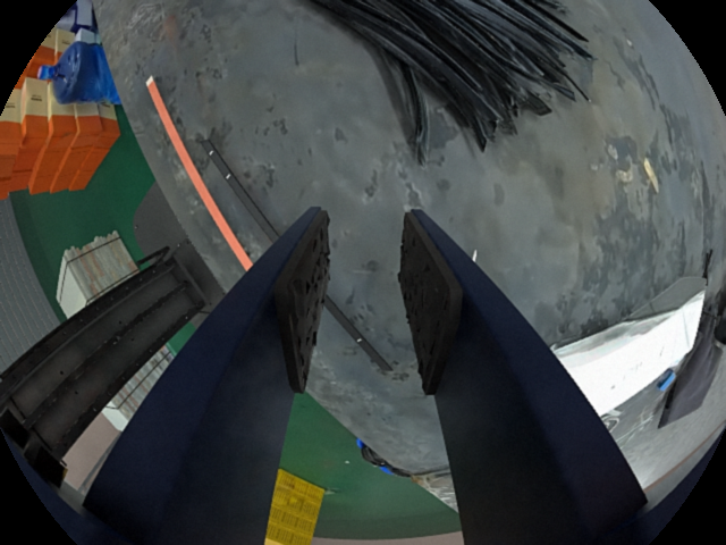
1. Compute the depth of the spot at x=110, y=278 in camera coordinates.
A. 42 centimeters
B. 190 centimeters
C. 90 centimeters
C.
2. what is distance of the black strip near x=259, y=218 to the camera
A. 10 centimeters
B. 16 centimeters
B.
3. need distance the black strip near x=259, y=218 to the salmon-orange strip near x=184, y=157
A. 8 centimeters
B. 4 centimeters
A.
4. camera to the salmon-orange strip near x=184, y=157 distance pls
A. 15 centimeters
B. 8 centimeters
A.
